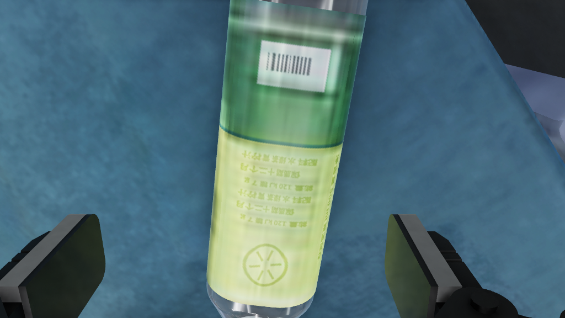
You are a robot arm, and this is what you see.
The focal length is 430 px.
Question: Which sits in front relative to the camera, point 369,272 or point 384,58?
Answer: point 384,58

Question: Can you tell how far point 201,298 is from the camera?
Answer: 28.2 centimeters

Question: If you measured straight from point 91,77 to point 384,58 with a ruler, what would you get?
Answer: 15.9 centimeters

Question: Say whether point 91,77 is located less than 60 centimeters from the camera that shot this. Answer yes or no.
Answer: yes

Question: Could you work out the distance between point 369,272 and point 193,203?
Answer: 11.9 centimeters

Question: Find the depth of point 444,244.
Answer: 11.5 centimeters

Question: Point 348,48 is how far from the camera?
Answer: 17.8 centimeters

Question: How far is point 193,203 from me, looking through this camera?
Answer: 25.9 centimeters

